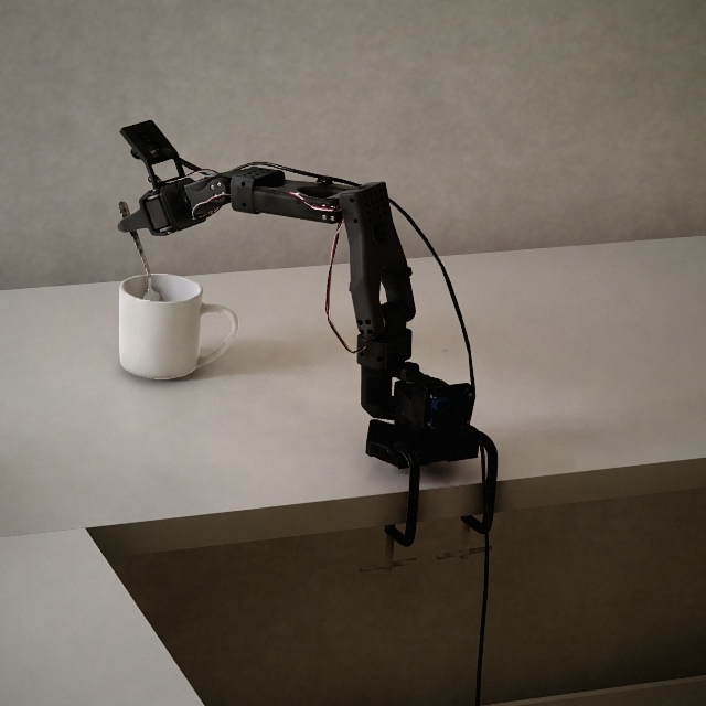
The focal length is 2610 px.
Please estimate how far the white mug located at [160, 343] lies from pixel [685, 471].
0.55 m
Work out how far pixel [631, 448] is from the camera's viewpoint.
2.60 m
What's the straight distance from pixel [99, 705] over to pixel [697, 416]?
0.86 m
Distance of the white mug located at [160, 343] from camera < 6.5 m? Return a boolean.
true
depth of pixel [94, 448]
2.52 m
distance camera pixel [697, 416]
2.69 m
